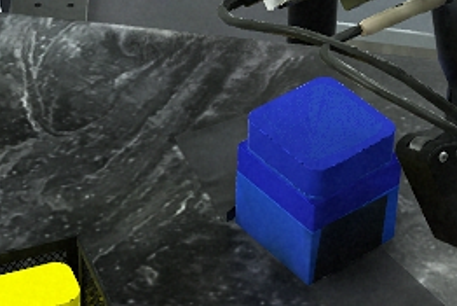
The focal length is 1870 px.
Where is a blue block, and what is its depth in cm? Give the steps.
Position in the image: (318, 254)
Endpoints: (237, 225), (390, 238)
Size in the image = √((390 - 237)² + (238 - 225)²) = 154 px
True size ≈ 8.4 cm
Depth = focal length · true size / size in the image = 1870 · 8.4 / 154 = 102.0 cm
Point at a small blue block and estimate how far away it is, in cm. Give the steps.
Position in the image: (320, 118)
Endpoints: (256, 186), (383, 115)
Size in the image = √((383 - 256)² + (186 - 115)²) = 145 px
True size ≈ 7.8 cm
Depth = focal length · true size / size in the image = 1870 · 7.8 / 145 = 100.6 cm
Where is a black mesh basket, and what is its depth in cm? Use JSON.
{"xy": [74, 247], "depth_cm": 93.9}
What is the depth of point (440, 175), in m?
0.853
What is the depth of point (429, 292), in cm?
99.4
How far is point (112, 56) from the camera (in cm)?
115.4
